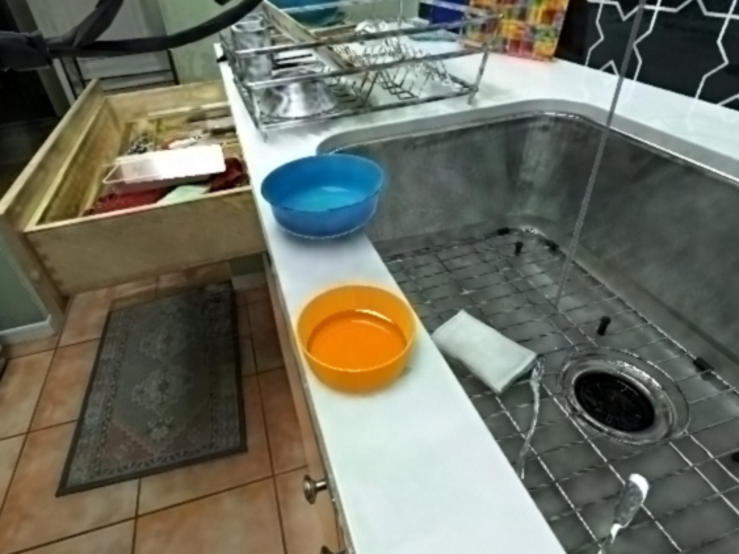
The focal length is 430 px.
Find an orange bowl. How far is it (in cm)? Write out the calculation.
Pixel: (341, 341)
Endpoints: (296, 339), (413, 339)
Size in pixels = 413 - 296 = 117 px
Physical size ≈ 7.2 cm
Distance from the camera = focal length · physical size / size in pixels = 430 · 7.2 / 117 = 26.5 cm
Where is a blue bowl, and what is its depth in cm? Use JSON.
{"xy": [303, 192], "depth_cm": 46.5}
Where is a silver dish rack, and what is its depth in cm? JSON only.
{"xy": [242, 80], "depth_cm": 55.9}
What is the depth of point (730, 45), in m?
0.57
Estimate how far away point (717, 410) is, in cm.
49.5
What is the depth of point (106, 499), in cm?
113.6
